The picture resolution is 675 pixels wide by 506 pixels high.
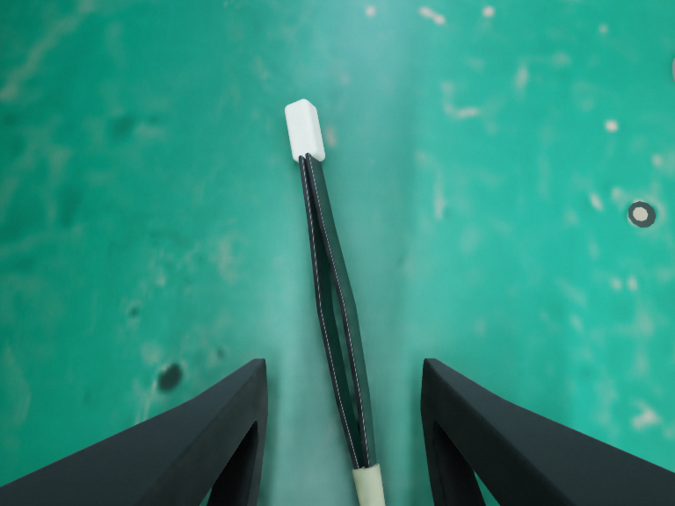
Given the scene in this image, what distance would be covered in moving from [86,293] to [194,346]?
0.120ft

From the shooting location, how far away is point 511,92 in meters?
0.167

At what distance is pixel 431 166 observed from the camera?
0.161m

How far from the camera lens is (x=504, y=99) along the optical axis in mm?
166

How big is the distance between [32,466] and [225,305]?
0.068 m

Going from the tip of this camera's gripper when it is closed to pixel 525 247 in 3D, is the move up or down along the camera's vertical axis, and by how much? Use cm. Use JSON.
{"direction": "up", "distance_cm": 3.2}

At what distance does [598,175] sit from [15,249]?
18.1 centimetres

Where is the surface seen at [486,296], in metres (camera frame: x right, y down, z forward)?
(0.044, 0.013, 0.152)

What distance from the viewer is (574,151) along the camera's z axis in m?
0.162

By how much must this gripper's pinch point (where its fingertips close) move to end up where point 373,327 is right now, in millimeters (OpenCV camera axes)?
(9, -8, 31)

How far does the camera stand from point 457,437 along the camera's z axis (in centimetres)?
8.7

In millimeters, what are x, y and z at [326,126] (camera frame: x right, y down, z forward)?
(-4, -40, 164)

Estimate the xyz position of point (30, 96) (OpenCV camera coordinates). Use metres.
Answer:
(-0.100, -0.051, 0.167)

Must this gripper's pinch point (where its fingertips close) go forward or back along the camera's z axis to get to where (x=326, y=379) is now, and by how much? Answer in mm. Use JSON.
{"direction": "forward", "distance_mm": 28}

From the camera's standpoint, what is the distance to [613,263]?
0.505ft

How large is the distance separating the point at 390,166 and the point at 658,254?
85 mm

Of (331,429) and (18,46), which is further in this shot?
(18,46)

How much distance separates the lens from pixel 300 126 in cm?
15.5

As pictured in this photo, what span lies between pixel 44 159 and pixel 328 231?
0.309 ft

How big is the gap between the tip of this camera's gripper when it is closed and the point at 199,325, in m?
0.053

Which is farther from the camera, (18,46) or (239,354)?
(18,46)

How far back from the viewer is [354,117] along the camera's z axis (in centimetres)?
16.5

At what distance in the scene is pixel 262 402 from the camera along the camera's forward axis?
111mm

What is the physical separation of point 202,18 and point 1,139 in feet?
0.249
